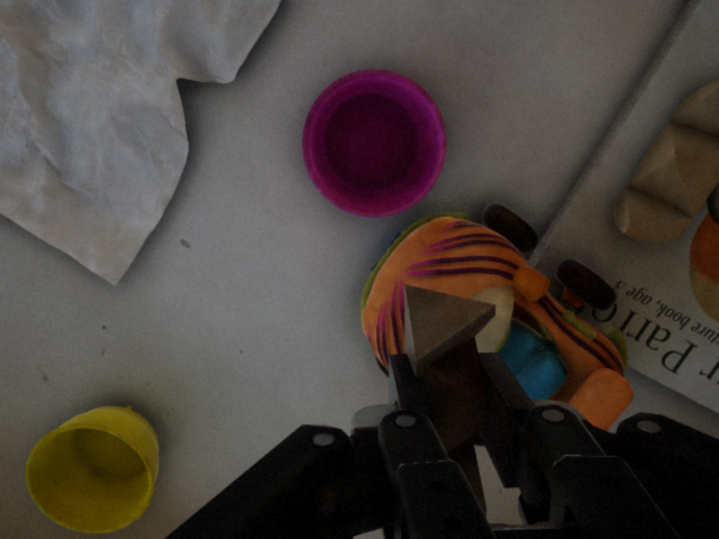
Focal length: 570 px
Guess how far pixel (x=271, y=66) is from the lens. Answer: 0.262 meters
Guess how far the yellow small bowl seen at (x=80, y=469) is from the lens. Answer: 0.302 meters
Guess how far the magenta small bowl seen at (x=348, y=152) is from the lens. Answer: 0.269 meters
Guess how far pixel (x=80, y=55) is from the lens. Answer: 0.250 meters
